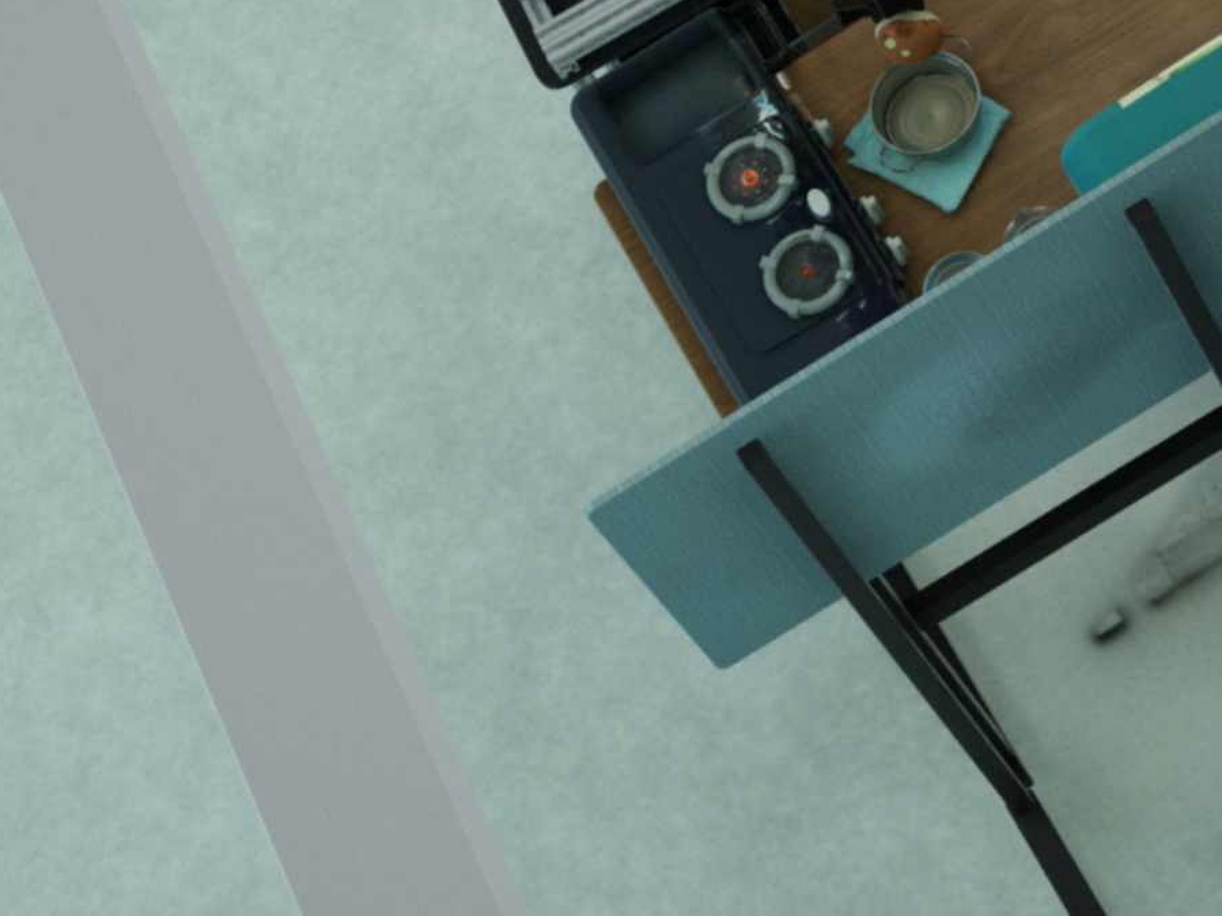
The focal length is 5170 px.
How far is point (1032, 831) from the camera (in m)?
4.929
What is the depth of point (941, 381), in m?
4.268
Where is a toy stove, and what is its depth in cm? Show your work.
Position in the image: (730, 146)
Opposite edges: (650, 251), (831, 146)
Apparent size = sqrt((831 - 650)**2 + (251 - 146)**2) = 209 px
Actual size ~ 18.4 cm
Distance = focal length * actual size / apparent size = 5170 * 18.4 / 209 = 455.2 cm
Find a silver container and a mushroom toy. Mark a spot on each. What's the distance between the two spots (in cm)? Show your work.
Silver container: pixel (920, 118), depth ~ 451.4 cm
Mushroom toy: pixel (896, 31), depth ~ 443.1 cm
Offset across the image ~ 7.8 cm
Depth offset = 451.4 - 443.1 = 8.3 cm
Total distance = sqrt(offset across the image**2 + depth offset**2) = sqrt(7.8**2 + 8.3**2) = 11.4 cm
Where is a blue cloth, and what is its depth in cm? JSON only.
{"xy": [934, 184], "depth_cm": 448.2}
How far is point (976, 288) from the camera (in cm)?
417.7
